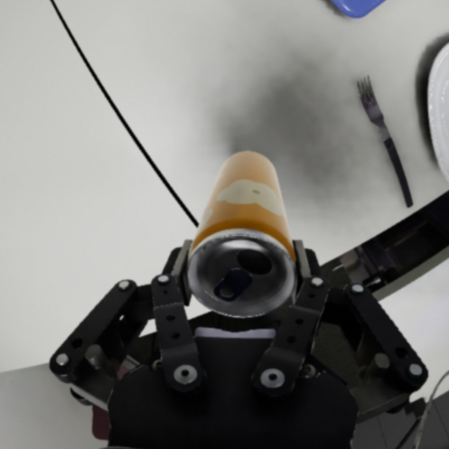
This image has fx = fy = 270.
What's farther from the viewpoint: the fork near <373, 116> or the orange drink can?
the fork

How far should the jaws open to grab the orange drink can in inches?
1.9 in

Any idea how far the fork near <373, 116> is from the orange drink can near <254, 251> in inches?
10.2 in

